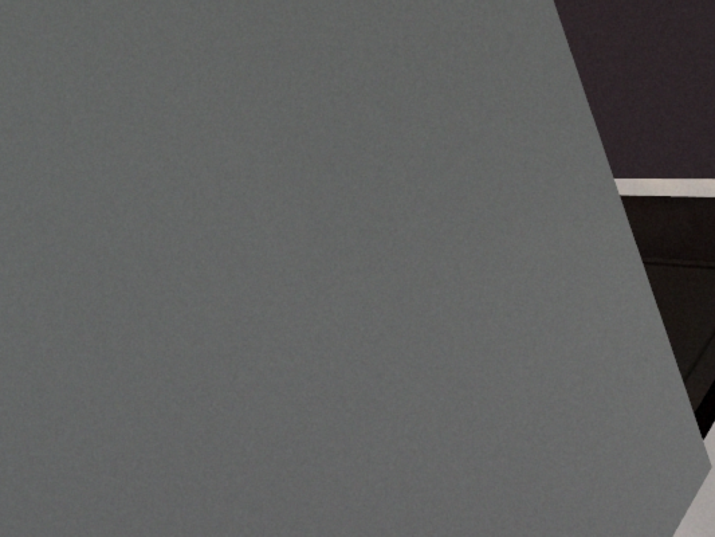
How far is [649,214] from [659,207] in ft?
0.099

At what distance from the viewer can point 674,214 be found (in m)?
2.420

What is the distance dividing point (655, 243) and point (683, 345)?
0.450m

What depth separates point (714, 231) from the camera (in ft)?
7.544

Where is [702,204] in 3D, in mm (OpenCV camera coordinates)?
(810, -149, 2403)

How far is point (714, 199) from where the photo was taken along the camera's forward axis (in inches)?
94.52

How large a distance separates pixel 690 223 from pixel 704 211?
0.166ft

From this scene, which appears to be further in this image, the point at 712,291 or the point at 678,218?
the point at 678,218

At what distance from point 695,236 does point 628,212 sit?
227 mm

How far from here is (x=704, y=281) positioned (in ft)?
6.853

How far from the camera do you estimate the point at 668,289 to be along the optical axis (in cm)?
211.6

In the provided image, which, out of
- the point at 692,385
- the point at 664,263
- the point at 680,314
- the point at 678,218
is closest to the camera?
the point at 692,385

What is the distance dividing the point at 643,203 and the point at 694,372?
2.362 feet

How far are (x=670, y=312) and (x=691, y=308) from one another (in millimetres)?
42

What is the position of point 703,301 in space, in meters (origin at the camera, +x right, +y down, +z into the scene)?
(0.690, 0.065, 2.040)

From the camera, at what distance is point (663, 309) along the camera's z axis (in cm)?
207.1

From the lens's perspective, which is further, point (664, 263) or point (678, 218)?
point (678, 218)

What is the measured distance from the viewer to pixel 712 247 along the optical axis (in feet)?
7.394

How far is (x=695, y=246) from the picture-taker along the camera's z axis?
228.4cm

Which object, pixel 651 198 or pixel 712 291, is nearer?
pixel 712 291

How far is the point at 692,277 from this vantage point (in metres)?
2.115

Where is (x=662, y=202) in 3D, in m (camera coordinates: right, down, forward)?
(0.739, -0.161, 2.482)

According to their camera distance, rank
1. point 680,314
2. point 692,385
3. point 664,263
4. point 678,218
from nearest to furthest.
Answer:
point 692,385 → point 680,314 → point 664,263 → point 678,218
